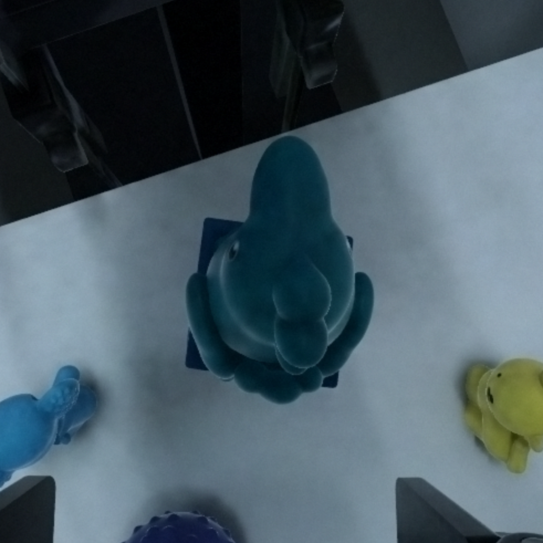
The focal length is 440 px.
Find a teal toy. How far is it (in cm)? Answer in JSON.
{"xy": [295, 283], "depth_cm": 8.5}
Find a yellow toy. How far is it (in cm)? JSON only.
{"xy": [502, 409], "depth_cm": 24.8}
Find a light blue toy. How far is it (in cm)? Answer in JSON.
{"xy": [11, 435], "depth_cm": 22.1}
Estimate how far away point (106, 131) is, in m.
0.75
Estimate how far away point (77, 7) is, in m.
0.23
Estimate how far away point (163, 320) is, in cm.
31.5
